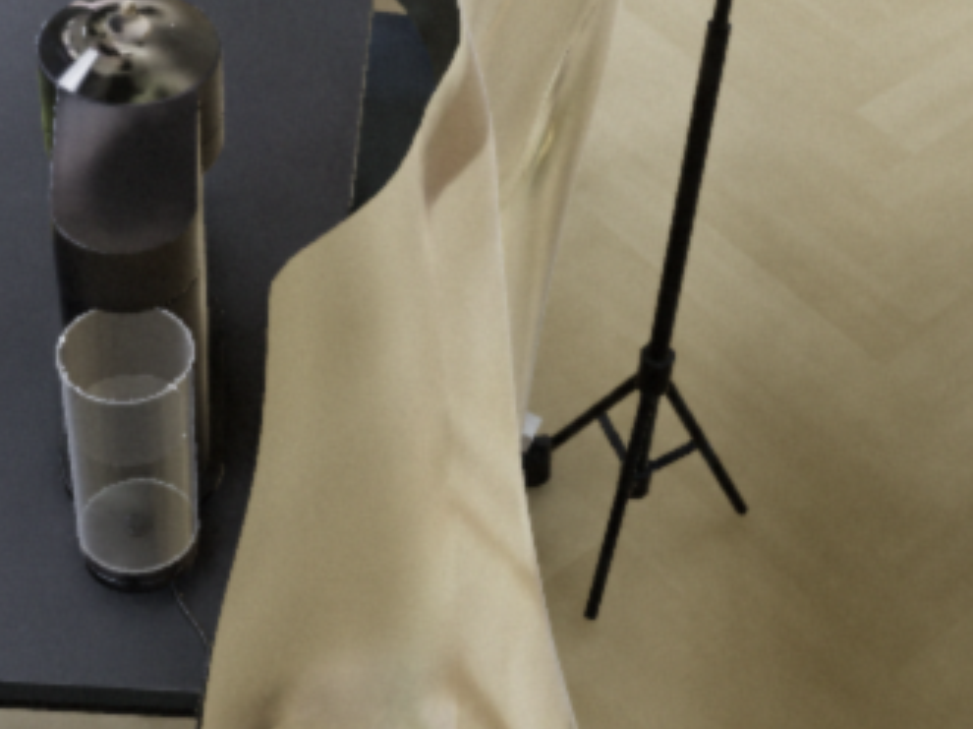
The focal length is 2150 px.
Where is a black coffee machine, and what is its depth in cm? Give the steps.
Position in the image: (113, 199)
Edges: (53, 254), (203, 245)
Size in the image = √((203 − 53)² + (254 − 245)²) = 150 px
Physical size ≈ 10.4 cm
Distance from the camera = focal length × physical size / size in the image = 2150 × 10.4 / 150 = 149.1 cm
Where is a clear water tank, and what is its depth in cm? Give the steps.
Position in the image: (140, 467)
Edges: (71, 468), (194, 454)
Size in the image = √((194 − 71)² + (468 − 454)²) = 124 px
Physical size ≈ 8.8 cm
Distance from the camera = focal length × physical size / size in the image = 2150 × 8.8 / 124 = 152.6 cm
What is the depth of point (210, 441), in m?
1.749
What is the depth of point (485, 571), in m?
1.476
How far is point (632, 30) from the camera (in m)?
3.357
